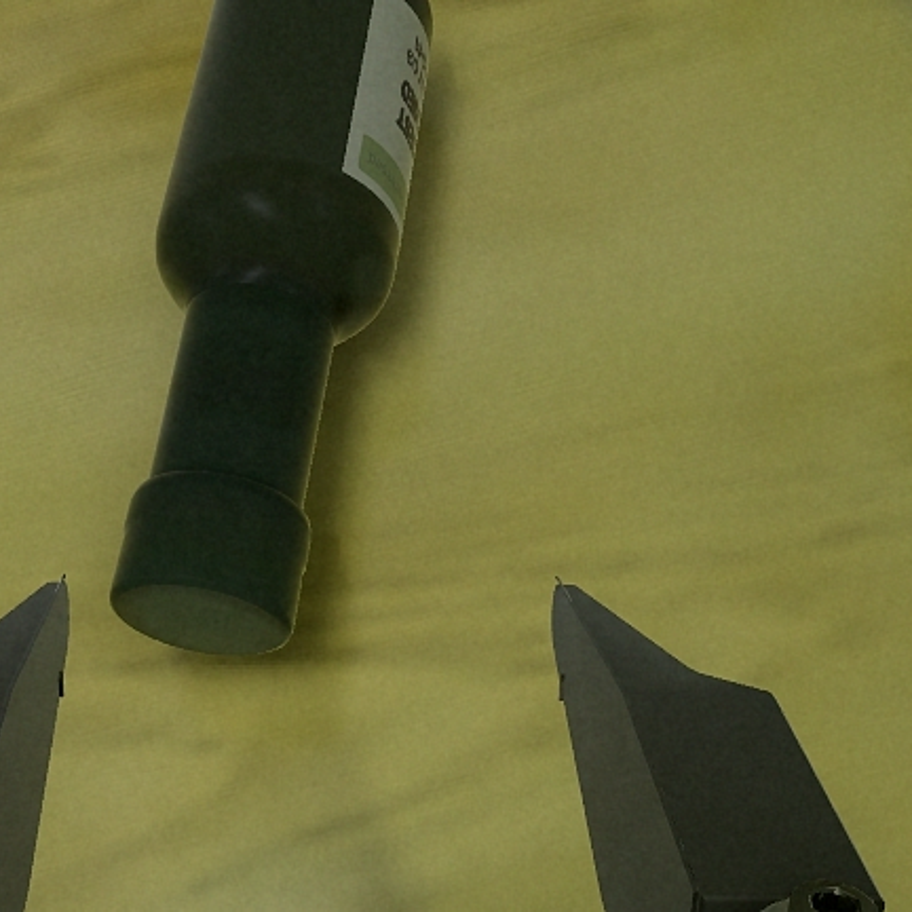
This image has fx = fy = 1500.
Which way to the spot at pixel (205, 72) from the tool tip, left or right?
Left
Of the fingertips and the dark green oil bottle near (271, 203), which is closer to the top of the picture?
The dark green oil bottle near (271, 203)
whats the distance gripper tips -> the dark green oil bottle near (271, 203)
Approx. 4.9 in
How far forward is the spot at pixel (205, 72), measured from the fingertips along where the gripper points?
Approx. 6.3 in
